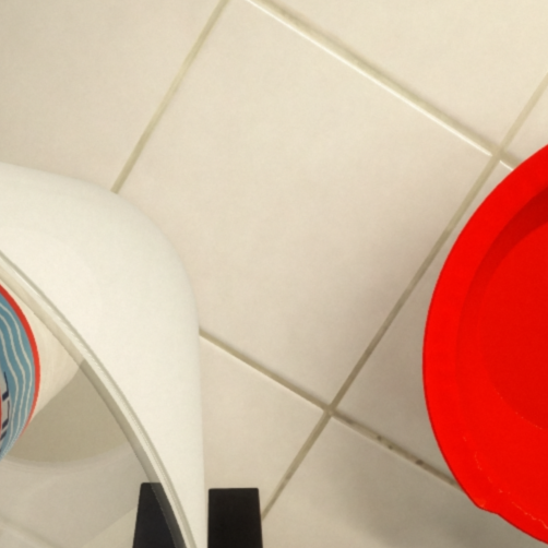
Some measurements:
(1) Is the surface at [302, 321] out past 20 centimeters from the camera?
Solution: Yes.
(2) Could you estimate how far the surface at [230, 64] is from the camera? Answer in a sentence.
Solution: The camera sees the surface at [230, 64] at a depth of 27.9 centimeters.
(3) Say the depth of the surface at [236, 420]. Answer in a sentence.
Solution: The camera's distance to the surface at [236, 420] comes out to 29.4 centimeters.
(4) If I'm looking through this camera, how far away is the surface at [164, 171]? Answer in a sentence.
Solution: From the viewpoint of this photo, the surface at [164, 171] is 28.2 centimeters away.
